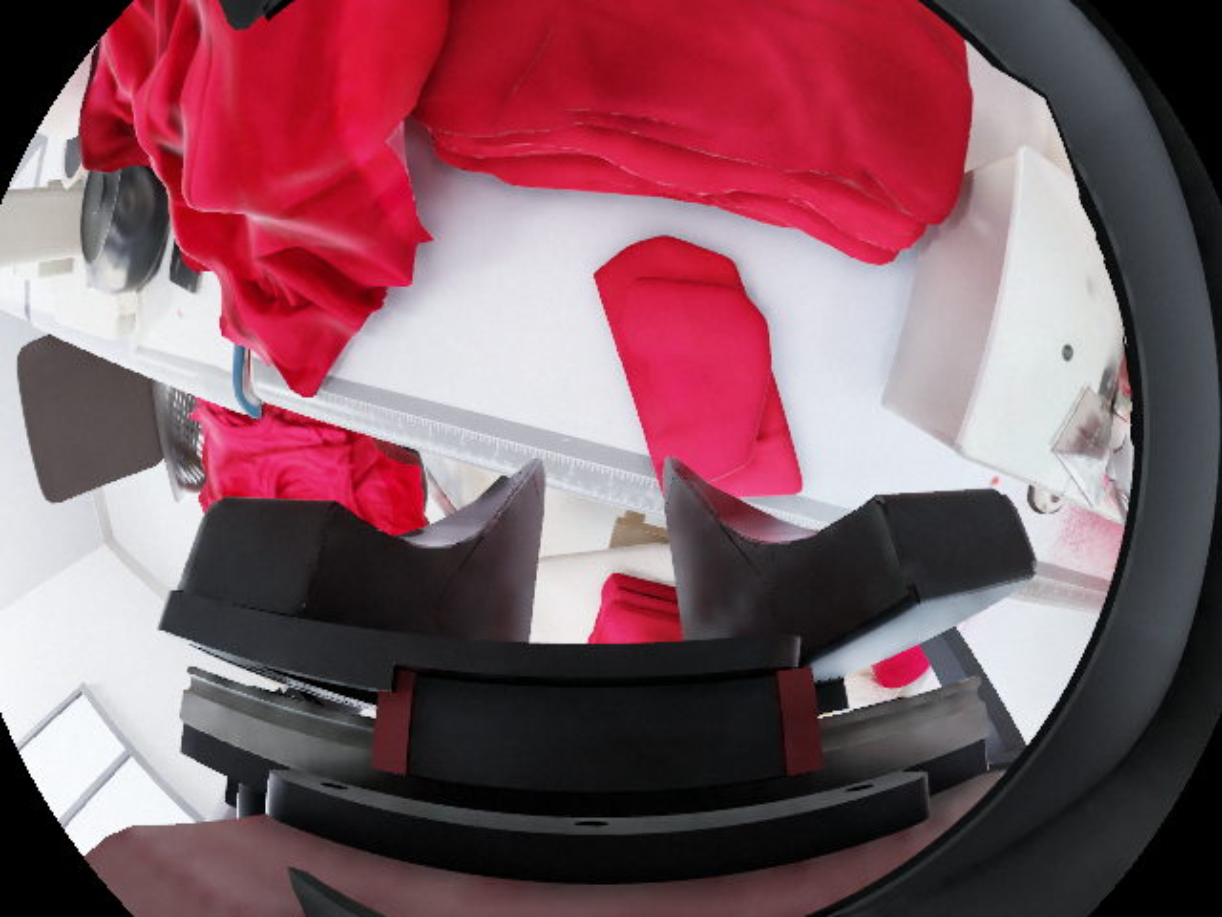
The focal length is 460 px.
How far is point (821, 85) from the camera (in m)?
0.125
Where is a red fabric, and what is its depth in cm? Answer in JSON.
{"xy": [697, 335], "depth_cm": 23.3}
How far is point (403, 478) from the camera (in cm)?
66.8
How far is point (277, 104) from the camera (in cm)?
8.8
